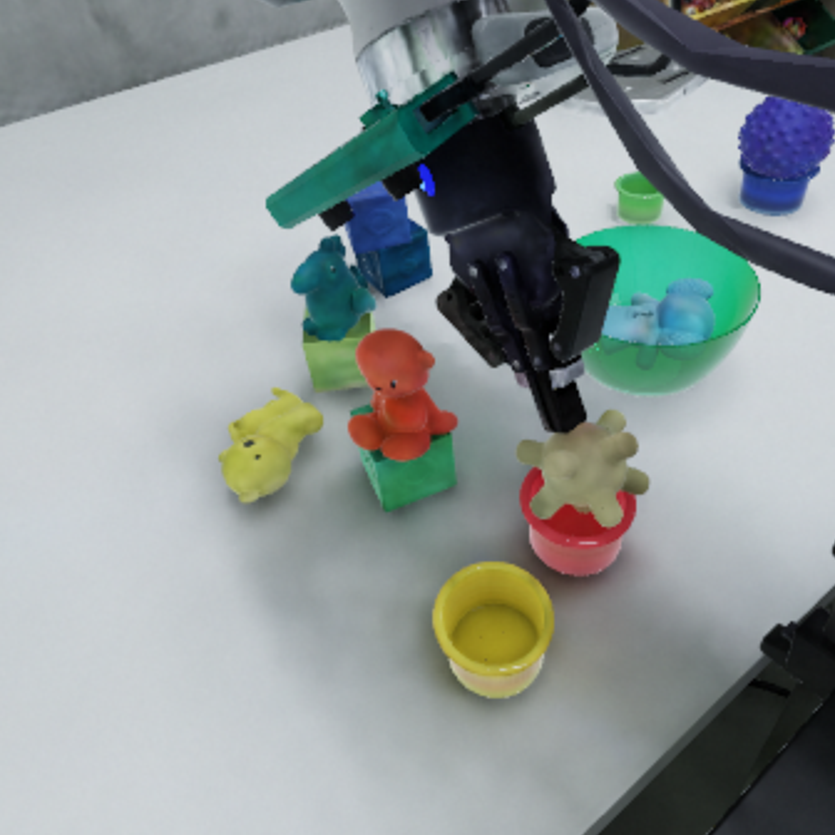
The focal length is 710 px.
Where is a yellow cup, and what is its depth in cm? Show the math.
Pixel: (513, 605)
Edge pixels: (447, 653), (549, 599)
Span in pixels = √((549 − 447)² + (653 − 599)²) = 115 px
Physical span ≈ 6.1 cm
Distance from the camera = focal length × physical span ÷ span in pixels = 710 × 6.1 ÷ 115 = 37.7 cm
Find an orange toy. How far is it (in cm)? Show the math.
Pixel: (406, 408)
Edge pixels: (398, 459), (411, 335)
Span in pixels = √((411 − 398)² + (459 − 335)²) = 125 px
Physical span ≈ 7.8 cm
Distance from the camera = focal length × physical span ÷ span in pixels = 710 × 7.8 ÷ 125 = 44.3 cm
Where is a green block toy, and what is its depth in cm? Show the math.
Pixel: (416, 485)
Edge pixels: (370, 480), (454, 465)
Span in pixels = √((454 − 370)² + (480 − 465)²) = 85 px
Physical span ≈ 5.8 cm
Distance from the camera = focal length × physical span ÷ span in pixels = 710 × 5.8 ÷ 85 = 48.4 cm
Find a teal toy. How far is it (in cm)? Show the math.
Pixel: (331, 311)
Edge pixels: (306, 256), (350, 329)
Span in pixels = √((350 − 306)² + (329 − 256)²) = 85 px
Physical span ≈ 6.7 cm
Distance from the camera = focal length × physical span ÷ span in pixels = 710 × 6.7 ÷ 85 = 56.0 cm
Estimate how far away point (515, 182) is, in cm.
35.4
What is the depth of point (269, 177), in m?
0.893
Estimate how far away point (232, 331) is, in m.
0.654
